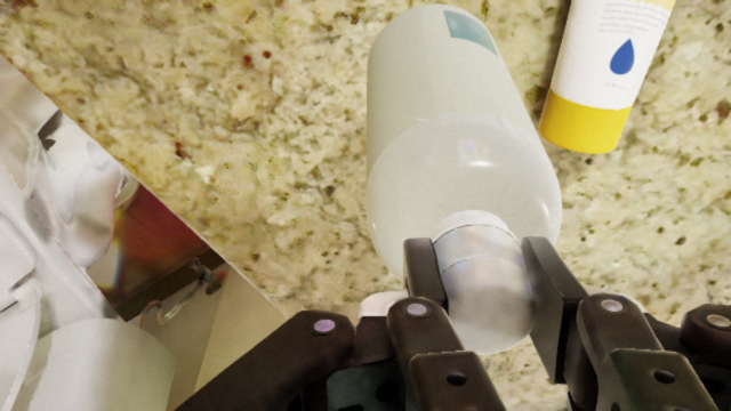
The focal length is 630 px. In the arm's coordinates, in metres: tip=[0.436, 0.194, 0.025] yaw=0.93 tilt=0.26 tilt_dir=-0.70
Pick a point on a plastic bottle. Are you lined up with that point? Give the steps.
Plastic bottle: at (446, 75)
Spot straight below the gripper: (458, 197)
Error right in the picture: about -0.005 m
Error up in the picture: about 0.030 m
Picture right, in the arm's axes = (cos(yaw), sin(yaw)) = (cos(0.93), sin(0.93)) = (0.598, 0.802)
Picture up, in the arm's axes = (-sin(yaw), cos(yaw)) = (-0.802, 0.598)
Move = error right * picture right + error up * picture up = -0.005 * (0.598, 0.802) + 0.030 * (-0.802, 0.598) = (-0.027, 0.014) m
Target = tip + move = (0.436, 0.194) + (-0.027, 0.014) = (0.409, 0.208) m
Length of the move = sqrt((-0.027)^2 + 0.014^2) = 0.030 m
Lined up (within 0.02 m)? 0.030 >= 0.02, so no
